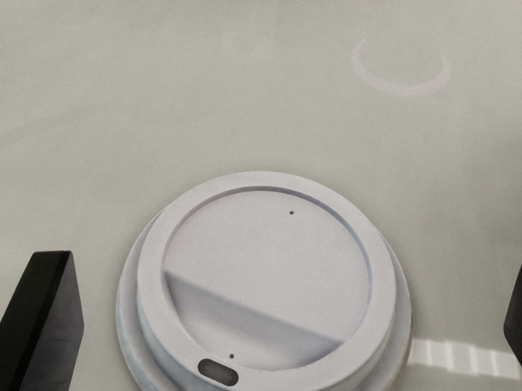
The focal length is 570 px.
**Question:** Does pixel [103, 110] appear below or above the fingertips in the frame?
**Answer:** Above

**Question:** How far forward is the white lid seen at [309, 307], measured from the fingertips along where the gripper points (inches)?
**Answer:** 0.9 in

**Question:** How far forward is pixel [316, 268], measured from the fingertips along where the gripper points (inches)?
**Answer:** 1.3 in

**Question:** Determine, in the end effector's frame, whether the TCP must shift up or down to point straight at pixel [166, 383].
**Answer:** Down

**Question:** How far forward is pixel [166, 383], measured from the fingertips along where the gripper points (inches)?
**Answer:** 0.3 in

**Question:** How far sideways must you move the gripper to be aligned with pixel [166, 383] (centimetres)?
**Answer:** Left by 3.0 cm

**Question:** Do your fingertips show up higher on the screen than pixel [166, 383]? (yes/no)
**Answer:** Yes

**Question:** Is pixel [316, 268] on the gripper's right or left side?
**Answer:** Right

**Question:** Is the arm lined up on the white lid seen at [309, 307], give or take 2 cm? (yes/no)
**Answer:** No

